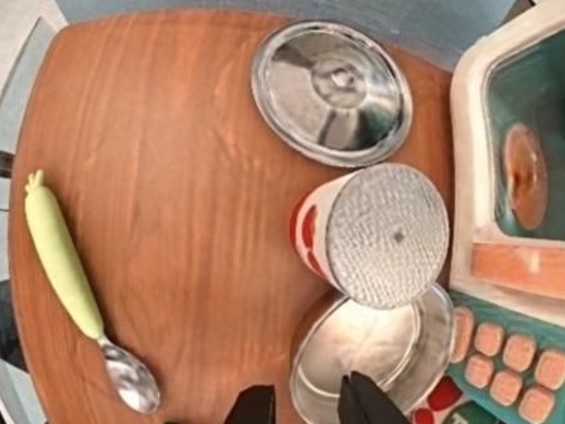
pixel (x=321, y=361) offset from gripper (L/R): 0.01 m to the right
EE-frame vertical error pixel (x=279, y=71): 0.16 m up
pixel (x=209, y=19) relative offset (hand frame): 0.06 m to the left, 0.20 m up and 0.03 m forward
